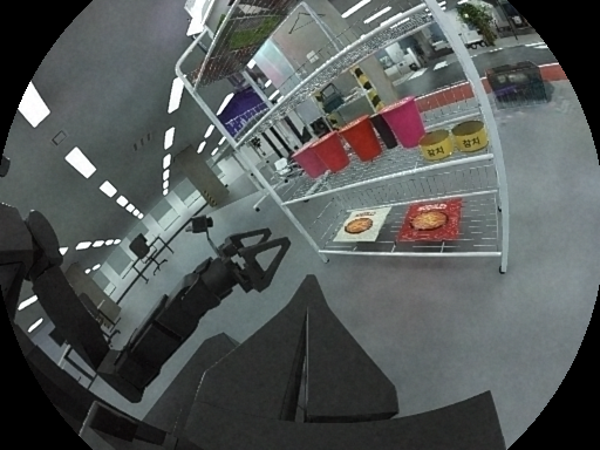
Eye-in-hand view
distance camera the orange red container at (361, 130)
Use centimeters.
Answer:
53.0 cm
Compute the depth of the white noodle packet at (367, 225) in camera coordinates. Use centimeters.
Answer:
73.8 cm
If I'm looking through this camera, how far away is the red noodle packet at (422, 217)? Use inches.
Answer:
22.6 in
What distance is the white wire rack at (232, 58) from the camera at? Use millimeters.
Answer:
522 mm
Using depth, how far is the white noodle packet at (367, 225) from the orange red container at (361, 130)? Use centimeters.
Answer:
34.5 cm
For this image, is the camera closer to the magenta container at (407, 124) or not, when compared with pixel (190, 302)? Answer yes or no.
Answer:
no
